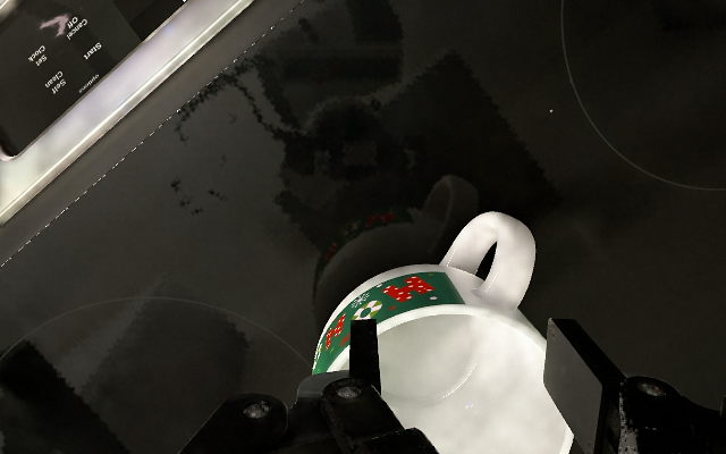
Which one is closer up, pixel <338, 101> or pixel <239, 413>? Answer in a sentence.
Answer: Between pixel <338, 101> and pixel <239, 413>, the one that comes first in depth is pixel <239, 413>.
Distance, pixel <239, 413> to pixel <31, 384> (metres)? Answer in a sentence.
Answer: The real-world distance between pixel <239, 413> and pixel <31, 384> is approximately 0.282 meters.
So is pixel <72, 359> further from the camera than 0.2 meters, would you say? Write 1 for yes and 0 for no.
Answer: 1
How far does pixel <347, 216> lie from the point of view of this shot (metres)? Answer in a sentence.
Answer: Seen from the camera, pixel <347, 216> lies at a depth of 0.320 meters.
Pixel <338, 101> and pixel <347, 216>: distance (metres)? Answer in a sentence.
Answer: The direct distance between pixel <338, 101> and pixel <347, 216> works out to 0.062 meters.
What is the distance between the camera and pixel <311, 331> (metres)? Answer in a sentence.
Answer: Relative to the camera, pixel <311, 331> sits at a depth of 0.337 meters.
